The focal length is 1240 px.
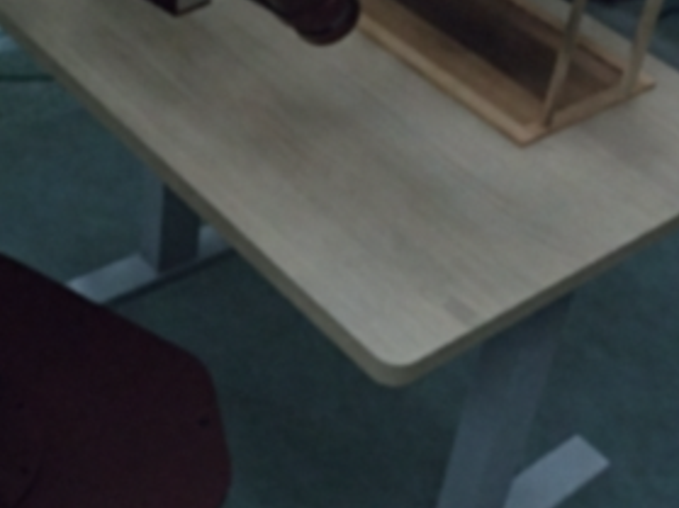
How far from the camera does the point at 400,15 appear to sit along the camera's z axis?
4.626 feet

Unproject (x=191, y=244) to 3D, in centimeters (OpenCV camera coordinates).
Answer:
(-21.7, -1.6, 186.2)

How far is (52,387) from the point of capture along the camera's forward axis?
4.551 ft

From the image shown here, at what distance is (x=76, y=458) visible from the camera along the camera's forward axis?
51.99 inches

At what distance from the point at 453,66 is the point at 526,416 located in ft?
1.312

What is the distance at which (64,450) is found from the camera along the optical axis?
1.326 meters

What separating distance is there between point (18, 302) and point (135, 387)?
188 millimetres

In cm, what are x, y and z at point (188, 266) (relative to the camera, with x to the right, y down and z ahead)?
(-22.2, 1.6, 187.9)

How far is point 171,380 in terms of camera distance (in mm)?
1415

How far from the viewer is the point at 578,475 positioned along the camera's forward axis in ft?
5.448

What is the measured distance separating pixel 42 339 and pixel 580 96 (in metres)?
0.660

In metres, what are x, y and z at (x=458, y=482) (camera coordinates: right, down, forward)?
(0.139, 0.263, 1.447)

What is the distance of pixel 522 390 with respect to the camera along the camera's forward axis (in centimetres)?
133.9

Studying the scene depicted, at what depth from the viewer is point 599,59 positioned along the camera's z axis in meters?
1.395

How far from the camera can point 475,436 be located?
4.558 ft
